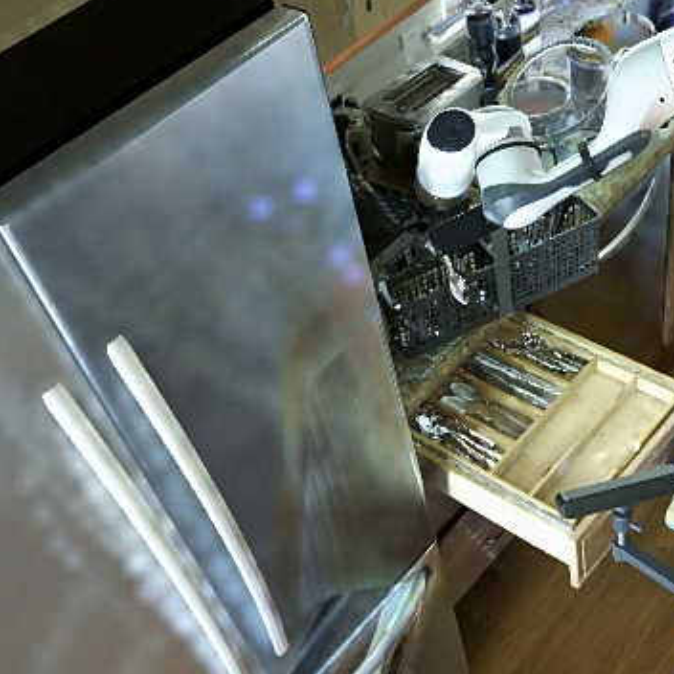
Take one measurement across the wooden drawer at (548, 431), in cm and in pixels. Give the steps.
Actual size ≈ 45.0 cm
Endpoints: (484, 515), (612, 350)
Size in the image = √((612 - 484)² + (515 - 350)²) = 209 px
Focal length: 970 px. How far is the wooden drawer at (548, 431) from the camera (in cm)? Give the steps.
Depth = focal length × actual size / size in the image = 970 × 45.0 / 209 = 208.9 cm
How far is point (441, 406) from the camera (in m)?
2.01
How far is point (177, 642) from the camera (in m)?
1.45
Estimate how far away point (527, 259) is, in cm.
201.2
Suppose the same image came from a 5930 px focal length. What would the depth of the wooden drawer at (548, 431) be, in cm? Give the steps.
Depth = focal length × actual size / size in the image = 5930 × 45.0 / 209 = 1276.8 cm
